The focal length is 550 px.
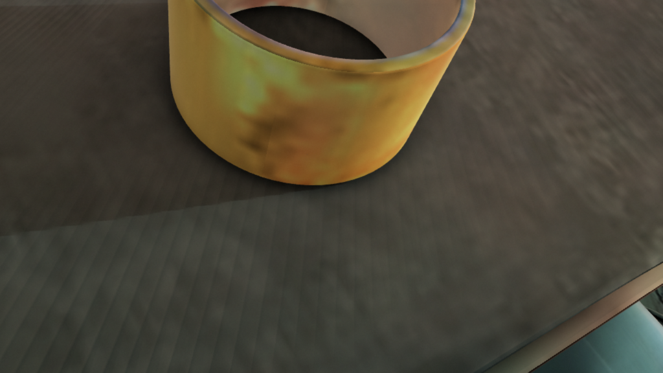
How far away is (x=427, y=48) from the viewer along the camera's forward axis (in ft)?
0.46

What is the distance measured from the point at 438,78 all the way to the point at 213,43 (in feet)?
0.20

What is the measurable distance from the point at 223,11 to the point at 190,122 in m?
0.05

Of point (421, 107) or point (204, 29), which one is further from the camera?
point (421, 107)

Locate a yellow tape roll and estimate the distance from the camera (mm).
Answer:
(239, 100), 143 mm

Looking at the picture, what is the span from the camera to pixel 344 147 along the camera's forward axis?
0.507ft

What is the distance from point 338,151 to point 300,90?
0.090 ft

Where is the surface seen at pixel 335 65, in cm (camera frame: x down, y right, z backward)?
(-2.8, 0.1, -12.8)

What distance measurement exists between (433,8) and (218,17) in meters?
0.08

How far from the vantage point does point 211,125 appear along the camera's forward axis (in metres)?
0.16

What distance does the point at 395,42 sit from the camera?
0.20 metres

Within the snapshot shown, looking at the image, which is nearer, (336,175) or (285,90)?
(285,90)

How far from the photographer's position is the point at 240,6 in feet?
0.66

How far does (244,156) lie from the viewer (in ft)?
0.53

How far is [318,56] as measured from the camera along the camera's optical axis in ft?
0.42

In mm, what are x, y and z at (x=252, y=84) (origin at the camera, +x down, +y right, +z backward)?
(-25, -19, -136)

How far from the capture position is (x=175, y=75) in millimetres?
164
